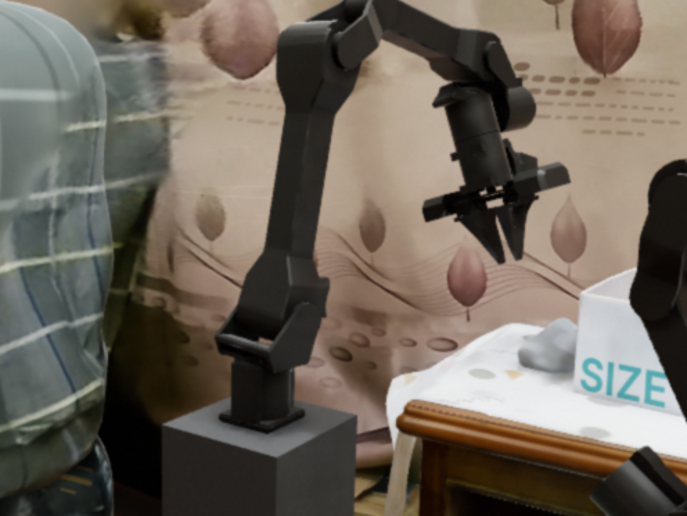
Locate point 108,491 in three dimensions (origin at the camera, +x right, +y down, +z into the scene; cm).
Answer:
(-39.6, 39.3, 149.4)

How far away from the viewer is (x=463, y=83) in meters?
1.101

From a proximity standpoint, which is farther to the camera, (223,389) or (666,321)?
(223,389)

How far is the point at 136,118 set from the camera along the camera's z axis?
1534mm

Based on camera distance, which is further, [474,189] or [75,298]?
[75,298]

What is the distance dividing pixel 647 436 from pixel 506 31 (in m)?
0.608

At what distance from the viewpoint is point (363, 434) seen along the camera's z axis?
4.567 feet

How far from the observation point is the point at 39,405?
135.2 centimetres

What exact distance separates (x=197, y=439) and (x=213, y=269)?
2.093ft

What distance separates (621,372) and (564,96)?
421mm

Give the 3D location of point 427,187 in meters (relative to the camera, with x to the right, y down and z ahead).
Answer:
(0.122, -0.102, 1.290)

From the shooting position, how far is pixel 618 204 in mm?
1197

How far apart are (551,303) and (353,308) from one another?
12.14 inches

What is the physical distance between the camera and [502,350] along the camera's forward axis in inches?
44.90

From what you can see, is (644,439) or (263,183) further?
(263,183)

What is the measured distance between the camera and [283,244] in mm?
868

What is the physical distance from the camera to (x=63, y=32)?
4.602 feet
